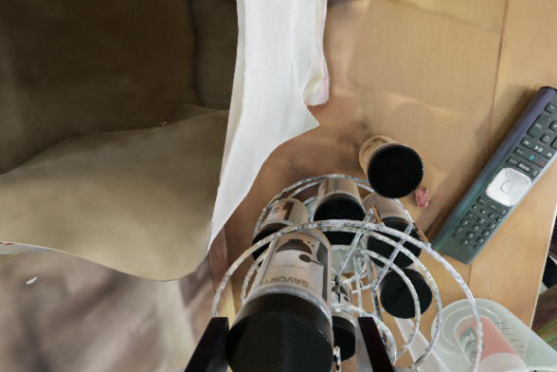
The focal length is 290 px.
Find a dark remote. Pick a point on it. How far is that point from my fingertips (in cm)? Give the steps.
Where the fingertips would meet: pixel (293, 329), depth ~ 13.1 cm
Dark remote: pixel (529, 141), depth ~ 27.4 cm
Forward = object depth - fingertip depth = 27.4 - 13.1 = 14.3 cm
Right of the fingertips ~ 22.0 cm
Down from the fingertips ~ -11.4 cm
Straight-line distance = sqrt(forward**2 + right**2 + down**2) = sqrt(14.3**2 + 22.0**2 + (-11.4)**2) = 28.6 cm
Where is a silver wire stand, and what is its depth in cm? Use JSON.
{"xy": [342, 263], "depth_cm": 20.5}
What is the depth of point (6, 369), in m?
0.135
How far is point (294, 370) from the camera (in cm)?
11.7
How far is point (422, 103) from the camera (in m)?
0.298
